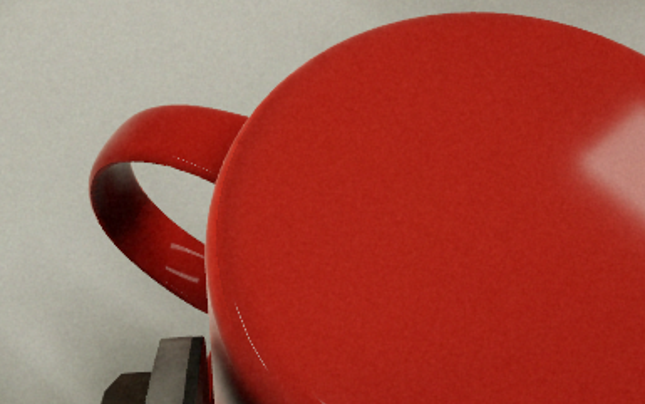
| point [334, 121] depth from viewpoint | 5.9 inches |
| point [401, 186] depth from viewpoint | 5.7 inches |
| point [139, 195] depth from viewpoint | 7.8 inches |
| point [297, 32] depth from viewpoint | 11.0 inches |
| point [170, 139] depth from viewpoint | 6.4 inches |
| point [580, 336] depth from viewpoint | 5.3 inches |
